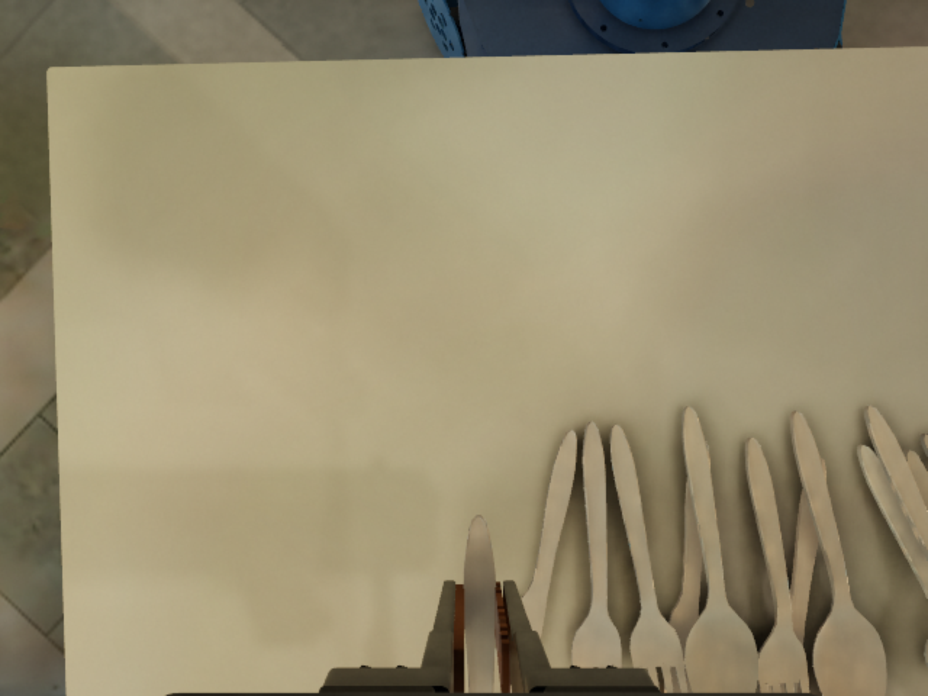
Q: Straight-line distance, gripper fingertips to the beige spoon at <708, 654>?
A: 16 cm
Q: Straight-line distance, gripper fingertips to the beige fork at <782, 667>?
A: 18 cm
